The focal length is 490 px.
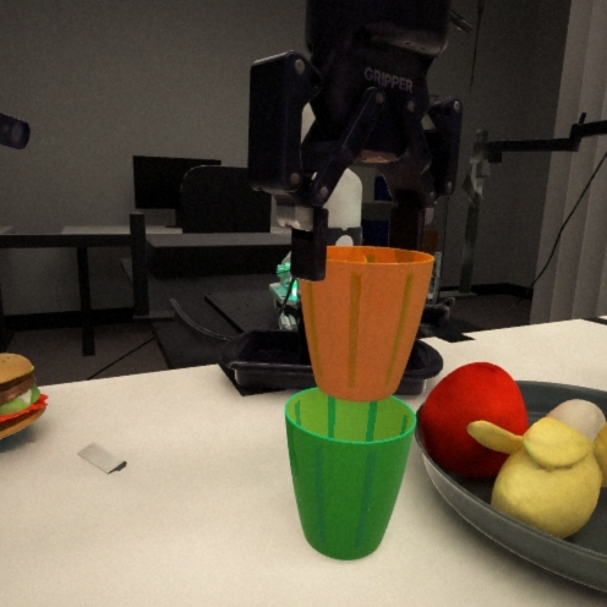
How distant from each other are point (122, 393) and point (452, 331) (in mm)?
642

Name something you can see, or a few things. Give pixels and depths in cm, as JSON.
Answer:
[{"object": "green cup", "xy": [371, 439], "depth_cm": 32.3}, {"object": "orange cup", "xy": [387, 285], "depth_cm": 24.8}]

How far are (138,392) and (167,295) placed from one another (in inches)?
26.44

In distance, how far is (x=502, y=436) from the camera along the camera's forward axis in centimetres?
32.0

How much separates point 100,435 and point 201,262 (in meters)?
1.009

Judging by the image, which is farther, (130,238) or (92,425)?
(130,238)

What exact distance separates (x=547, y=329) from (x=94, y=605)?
2.497ft

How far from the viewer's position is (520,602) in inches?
10.22

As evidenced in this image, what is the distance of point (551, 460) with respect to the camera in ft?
0.939

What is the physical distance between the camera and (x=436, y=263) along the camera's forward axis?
1.048m

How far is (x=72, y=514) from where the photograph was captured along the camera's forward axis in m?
0.320

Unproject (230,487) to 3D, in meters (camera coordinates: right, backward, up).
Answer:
(-0.053, -0.354, -0.133)

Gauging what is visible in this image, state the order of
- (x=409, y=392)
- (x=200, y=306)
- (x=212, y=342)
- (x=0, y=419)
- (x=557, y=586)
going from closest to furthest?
(x=557, y=586)
(x=0, y=419)
(x=409, y=392)
(x=212, y=342)
(x=200, y=306)

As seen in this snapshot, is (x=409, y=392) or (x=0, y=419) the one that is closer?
(x=0, y=419)

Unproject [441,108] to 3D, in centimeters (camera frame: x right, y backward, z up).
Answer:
(8.0, -28.5, 11.4)

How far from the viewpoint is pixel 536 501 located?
0.277 metres

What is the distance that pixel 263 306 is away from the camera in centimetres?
103.2

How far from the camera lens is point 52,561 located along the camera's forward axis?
28.0cm
